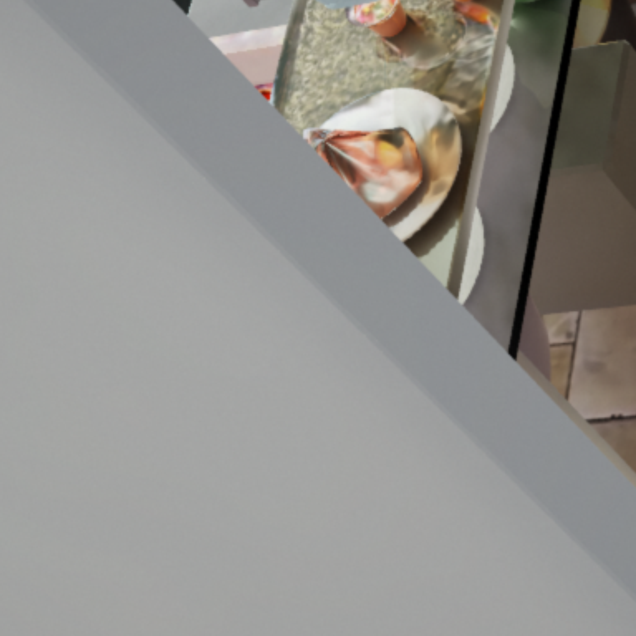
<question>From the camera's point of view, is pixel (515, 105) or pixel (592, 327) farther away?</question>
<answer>pixel (592, 327)</answer>
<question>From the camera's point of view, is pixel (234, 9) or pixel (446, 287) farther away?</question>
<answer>pixel (234, 9)</answer>
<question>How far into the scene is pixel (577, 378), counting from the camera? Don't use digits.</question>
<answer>fifteen feet</answer>
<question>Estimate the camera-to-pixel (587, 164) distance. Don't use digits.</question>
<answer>thirteen feet</answer>
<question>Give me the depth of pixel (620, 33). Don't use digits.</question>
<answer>fourteen feet</answer>
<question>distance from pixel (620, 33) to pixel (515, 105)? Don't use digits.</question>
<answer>three feet</answer>
